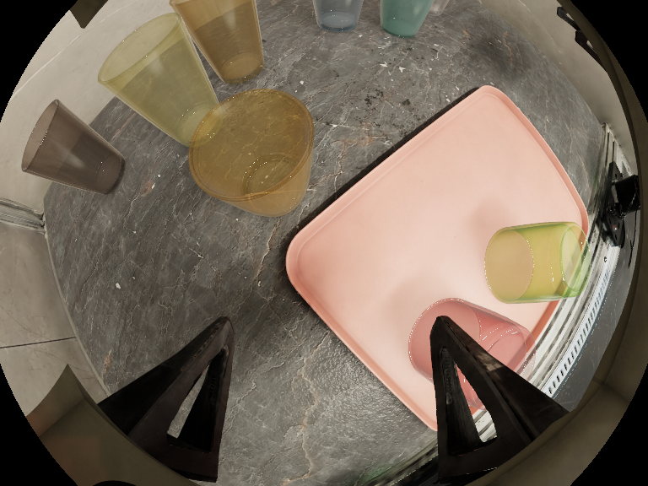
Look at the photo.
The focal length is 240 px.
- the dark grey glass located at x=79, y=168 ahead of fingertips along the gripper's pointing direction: 11cm
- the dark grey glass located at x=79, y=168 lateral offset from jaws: left: 28cm
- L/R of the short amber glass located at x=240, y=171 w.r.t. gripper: left
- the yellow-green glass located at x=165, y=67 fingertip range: 21cm
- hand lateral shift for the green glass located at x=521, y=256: right: 16cm
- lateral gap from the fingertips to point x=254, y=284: left: 7cm
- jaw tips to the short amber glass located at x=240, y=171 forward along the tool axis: 15cm
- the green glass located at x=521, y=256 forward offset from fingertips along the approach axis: 7cm
